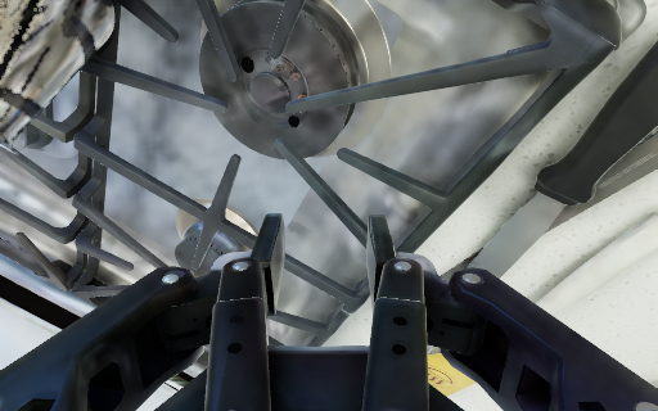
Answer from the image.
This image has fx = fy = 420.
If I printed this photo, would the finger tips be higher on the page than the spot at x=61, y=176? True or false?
False.
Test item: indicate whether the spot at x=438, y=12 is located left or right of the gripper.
Should be right.
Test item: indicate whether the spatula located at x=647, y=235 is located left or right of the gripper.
Should be right.
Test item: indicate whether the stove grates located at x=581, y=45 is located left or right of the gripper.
Should be right.
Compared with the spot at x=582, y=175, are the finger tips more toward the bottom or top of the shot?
The finger tips are closer to the bottom edge than the spot at x=582, y=175.
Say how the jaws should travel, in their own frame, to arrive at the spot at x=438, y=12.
You'd move 2.9 in right, 3.4 in up and 5.8 in forward.
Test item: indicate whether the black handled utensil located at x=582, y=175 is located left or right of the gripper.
Should be right.
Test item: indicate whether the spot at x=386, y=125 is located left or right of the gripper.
Should be right.
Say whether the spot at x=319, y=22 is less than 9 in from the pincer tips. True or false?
True.
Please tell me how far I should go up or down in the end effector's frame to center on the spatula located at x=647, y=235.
Move 1.9 in down.
